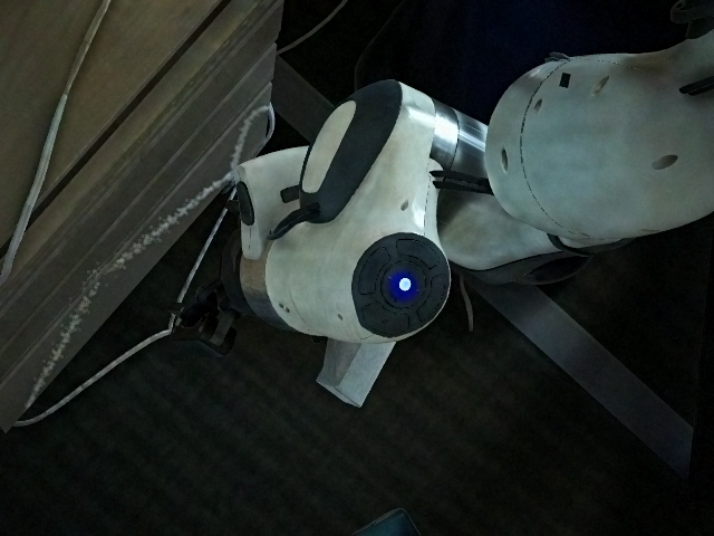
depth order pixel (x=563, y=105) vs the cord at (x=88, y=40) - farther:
The cord at (x=88, y=40).
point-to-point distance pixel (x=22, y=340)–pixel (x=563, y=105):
3 feet.
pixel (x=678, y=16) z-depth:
5 feet.
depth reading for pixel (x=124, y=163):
6 feet.
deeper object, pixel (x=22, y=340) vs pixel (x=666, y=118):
Pixel (x=22, y=340).
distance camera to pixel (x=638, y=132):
5 feet.
